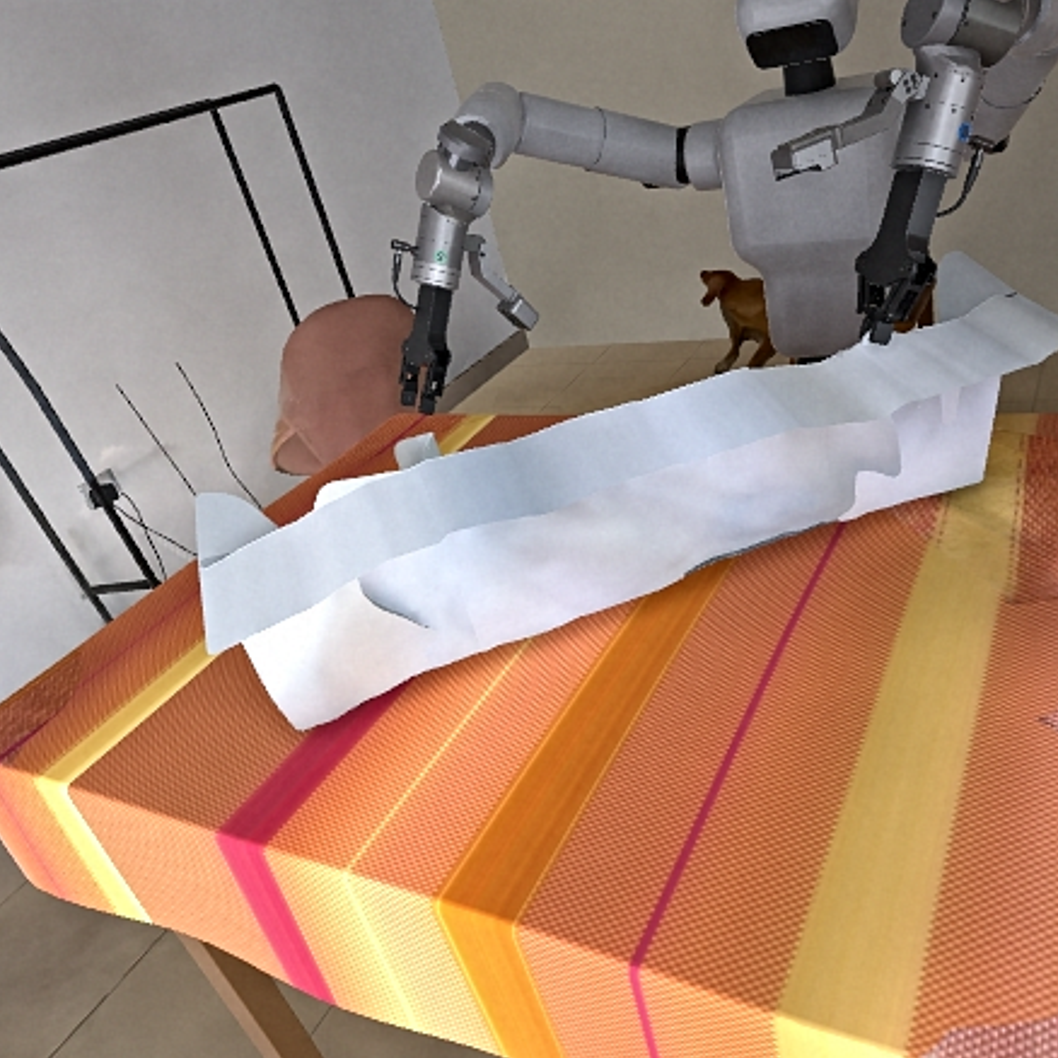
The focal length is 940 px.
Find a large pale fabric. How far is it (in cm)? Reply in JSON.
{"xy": [503, 566], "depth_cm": 88.3}
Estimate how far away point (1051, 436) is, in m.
1.083
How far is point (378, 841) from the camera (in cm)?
76.1
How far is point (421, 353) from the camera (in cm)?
113.1
